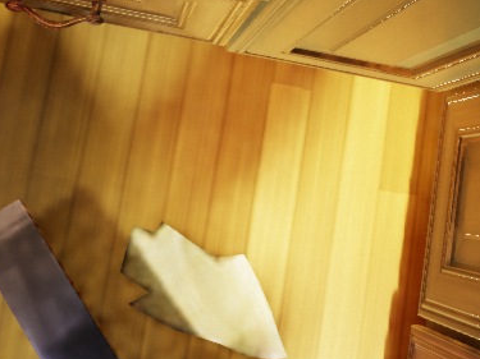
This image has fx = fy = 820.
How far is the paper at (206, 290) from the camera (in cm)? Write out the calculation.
Actual span ≈ 20.9 cm
Endpoints: (124, 257), (273, 318)
Span in pixels = sqrt((273 - 124)^2 + (318 - 257)^2) = 161 px
Distance = focal length * actual span / span in pixels = 820 * 20.9 / 161 = 106.4 cm
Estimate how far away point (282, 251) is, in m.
1.09
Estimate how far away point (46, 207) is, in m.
1.03
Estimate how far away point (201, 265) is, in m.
1.06
